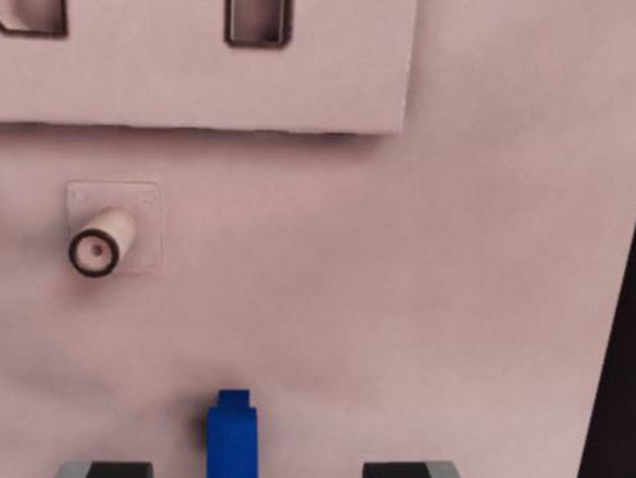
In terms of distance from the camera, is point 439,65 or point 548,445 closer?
point 439,65

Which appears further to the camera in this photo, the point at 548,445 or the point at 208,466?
the point at 548,445

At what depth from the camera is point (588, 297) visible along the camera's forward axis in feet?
0.41

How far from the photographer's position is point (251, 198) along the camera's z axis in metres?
0.11

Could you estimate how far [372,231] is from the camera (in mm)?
116

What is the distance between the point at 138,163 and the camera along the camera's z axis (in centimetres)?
10.7

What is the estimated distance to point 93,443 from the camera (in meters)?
0.12

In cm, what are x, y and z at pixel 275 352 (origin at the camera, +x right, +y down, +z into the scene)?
(-0.9, 2.3, 12.2)

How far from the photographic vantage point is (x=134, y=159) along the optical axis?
0.351 feet

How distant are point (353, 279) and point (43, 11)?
0.08m

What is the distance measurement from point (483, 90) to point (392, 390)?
62 millimetres

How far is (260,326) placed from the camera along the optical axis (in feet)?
0.39

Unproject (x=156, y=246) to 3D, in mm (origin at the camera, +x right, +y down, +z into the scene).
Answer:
(-31, 1, 110)

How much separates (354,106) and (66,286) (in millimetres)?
65

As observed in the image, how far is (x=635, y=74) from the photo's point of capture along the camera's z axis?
11.4 centimetres

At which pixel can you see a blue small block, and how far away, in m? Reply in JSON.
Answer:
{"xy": [228, 415], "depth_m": 0.111}

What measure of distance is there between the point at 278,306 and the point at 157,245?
2.7cm
